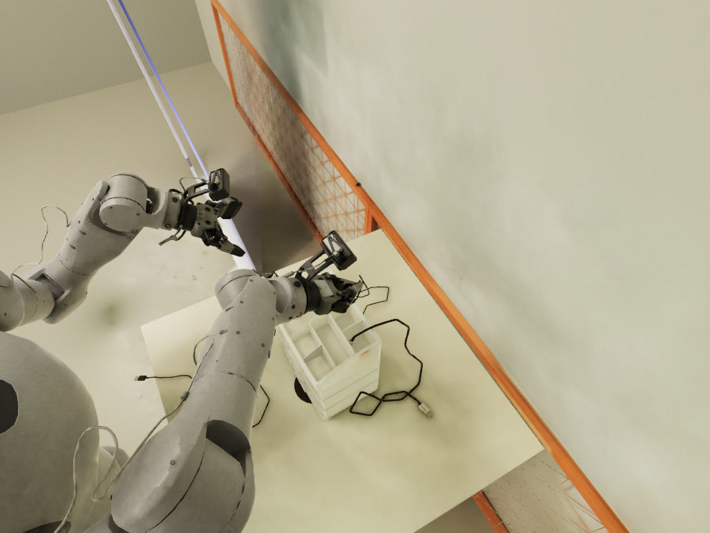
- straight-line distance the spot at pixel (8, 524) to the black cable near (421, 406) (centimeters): 81.8
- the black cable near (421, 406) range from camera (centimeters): 106.7
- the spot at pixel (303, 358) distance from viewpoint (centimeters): 91.0
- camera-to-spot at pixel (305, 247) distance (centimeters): 237.0
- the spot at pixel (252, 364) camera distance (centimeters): 54.5
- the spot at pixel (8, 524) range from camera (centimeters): 46.1
